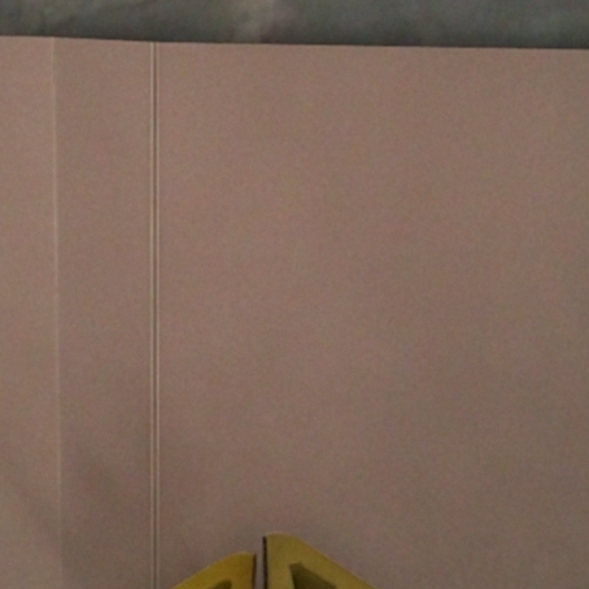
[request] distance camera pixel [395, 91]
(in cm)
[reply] Its depth is about 13.6 centimeters.
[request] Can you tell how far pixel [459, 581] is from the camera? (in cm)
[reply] Somewhere near 14.6 centimeters.
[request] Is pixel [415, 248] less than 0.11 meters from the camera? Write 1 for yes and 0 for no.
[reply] 0
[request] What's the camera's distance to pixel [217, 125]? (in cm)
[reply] 13.4 centimeters.
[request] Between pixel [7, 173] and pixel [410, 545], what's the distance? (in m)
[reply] It's about 0.105 meters.
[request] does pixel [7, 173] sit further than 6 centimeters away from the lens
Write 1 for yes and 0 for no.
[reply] 1
